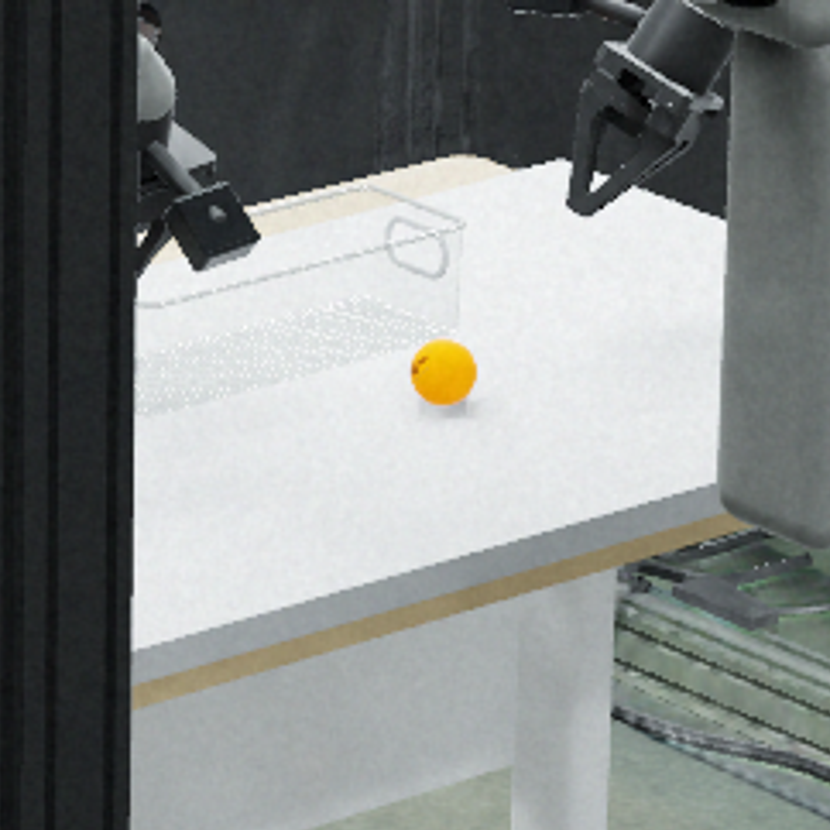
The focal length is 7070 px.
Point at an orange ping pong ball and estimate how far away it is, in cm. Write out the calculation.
Position in the image: (451, 365)
Edge pixels: (408, 372), (475, 372)
Size in pixels = 475 - 408 = 67 px
True size ≈ 4.0 cm
Distance from the camera = focal length * true size / size in pixels = 7070 * 4.0 / 67 = 422.1 cm
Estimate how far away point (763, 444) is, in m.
3.798
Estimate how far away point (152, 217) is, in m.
4.151
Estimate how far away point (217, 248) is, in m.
4.083
